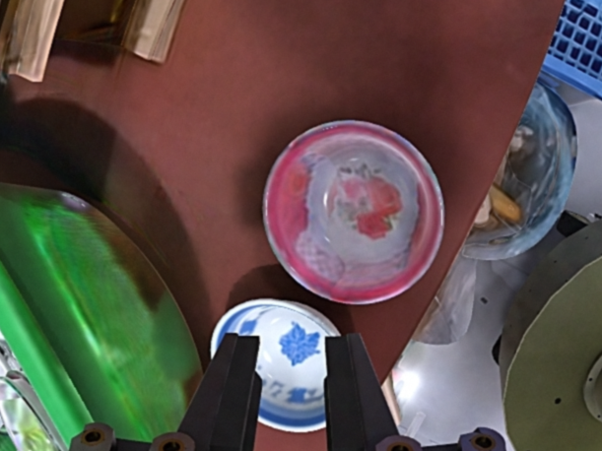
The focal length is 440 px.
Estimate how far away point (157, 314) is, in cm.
23.8
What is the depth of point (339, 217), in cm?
23.1
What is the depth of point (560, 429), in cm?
64.2
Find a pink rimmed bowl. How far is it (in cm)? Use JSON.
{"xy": [370, 245], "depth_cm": 22.7}
